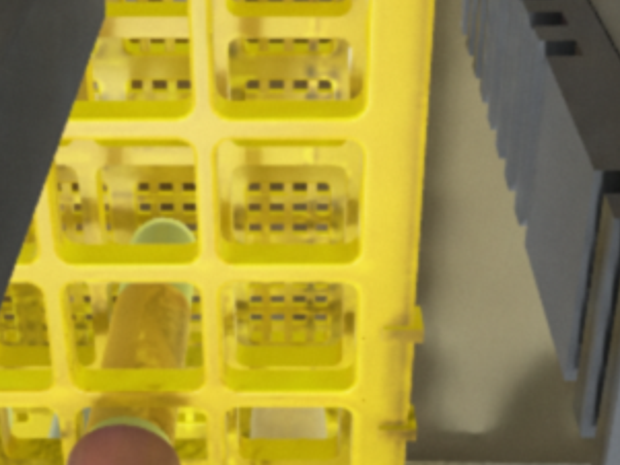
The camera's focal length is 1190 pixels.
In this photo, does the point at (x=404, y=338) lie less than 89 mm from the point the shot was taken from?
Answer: no
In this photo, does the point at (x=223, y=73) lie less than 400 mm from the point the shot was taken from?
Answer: yes
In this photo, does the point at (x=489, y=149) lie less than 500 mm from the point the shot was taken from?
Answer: yes
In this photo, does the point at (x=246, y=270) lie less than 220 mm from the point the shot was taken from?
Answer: yes
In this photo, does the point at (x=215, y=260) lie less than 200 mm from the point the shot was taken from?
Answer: yes
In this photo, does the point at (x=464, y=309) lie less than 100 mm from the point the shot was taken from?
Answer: no
